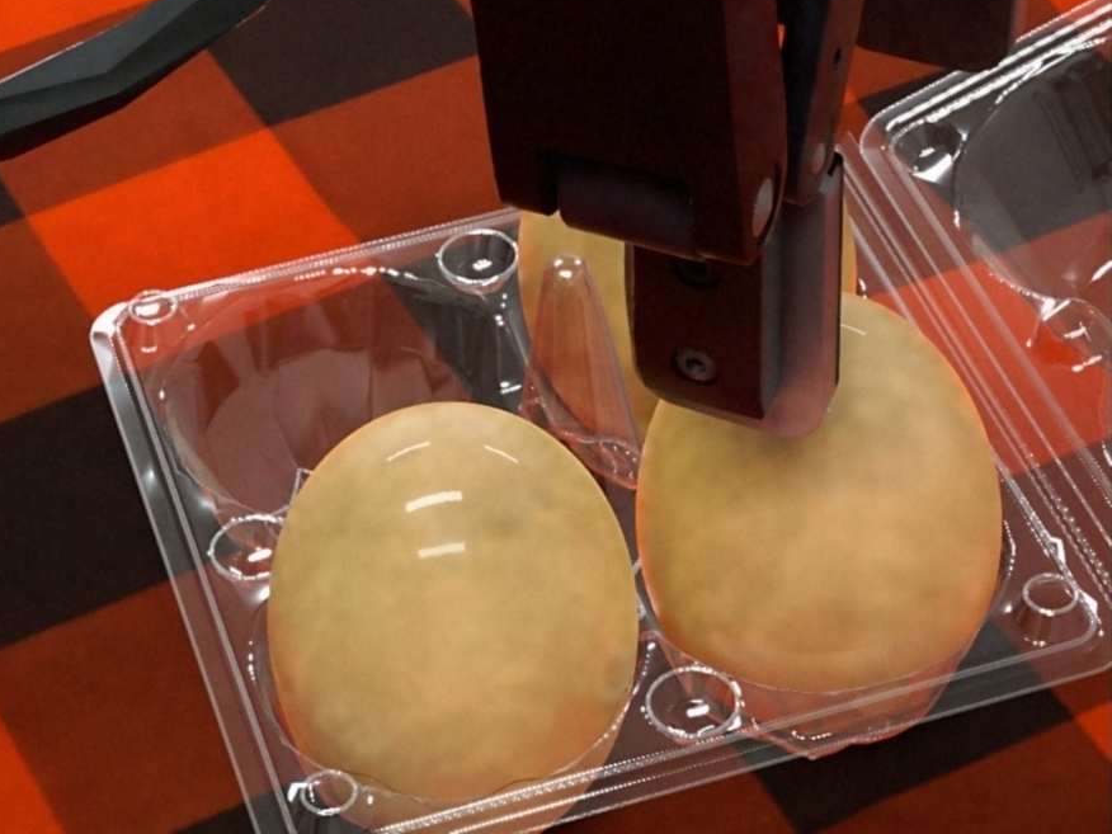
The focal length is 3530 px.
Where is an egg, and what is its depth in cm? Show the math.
Position in the image: (427, 521)
Endpoints: (453, 402), (453, 797)
Size in the image = 797 - 402 = 395 px
True size: about 4.6 cm
Distance = focal length * true size / size in the image = 3530 * 4.6 / 395 = 41.1 cm
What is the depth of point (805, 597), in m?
0.413
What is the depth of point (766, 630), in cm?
41.7
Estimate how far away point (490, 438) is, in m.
0.407
